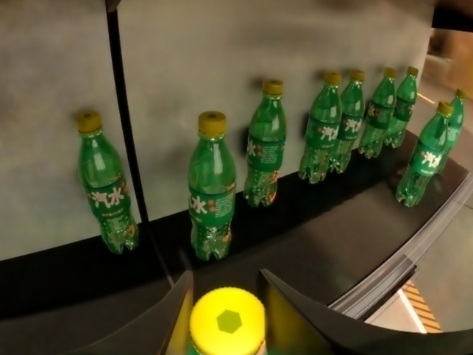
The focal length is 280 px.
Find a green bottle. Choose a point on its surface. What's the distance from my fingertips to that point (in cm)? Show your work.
Where the fingertips would meet: at (223, 276), depth ≈ 11.5 cm
Green bottle: at (212, 155), depth ≈ 30.5 cm
Ahead = object depth − fingertip depth = 30.5 − 11.5 = 19.0 cm
Right of the fingertips ≈ 0.0 cm
Down from the fingertips ≈ -5.3 cm
Total distance = √(ahead² + right² + down²) = √(19.0² + 0.0² + (-5.3)²) = 19.7 cm
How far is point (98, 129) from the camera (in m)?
0.310
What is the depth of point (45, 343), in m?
0.276
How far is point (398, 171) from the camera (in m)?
0.584
